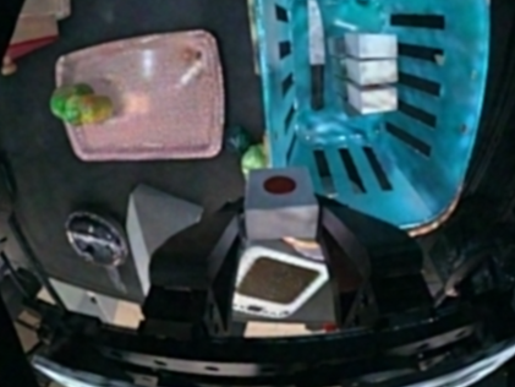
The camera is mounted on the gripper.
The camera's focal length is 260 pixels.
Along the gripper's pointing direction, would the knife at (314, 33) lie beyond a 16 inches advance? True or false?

false

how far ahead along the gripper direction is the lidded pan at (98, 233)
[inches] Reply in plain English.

The along-axis distance from the fingertips to the lidded pan at (98, 233) works out to 5.2 inches.

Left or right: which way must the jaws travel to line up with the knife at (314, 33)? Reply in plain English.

Horizontally, the knife at (314, 33) is offset from the gripper to the right.

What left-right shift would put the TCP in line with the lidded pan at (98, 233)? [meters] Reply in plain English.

The side-to-side move that centers the gripper on the lidded pan at (98, 233) is 0.260 meters left.

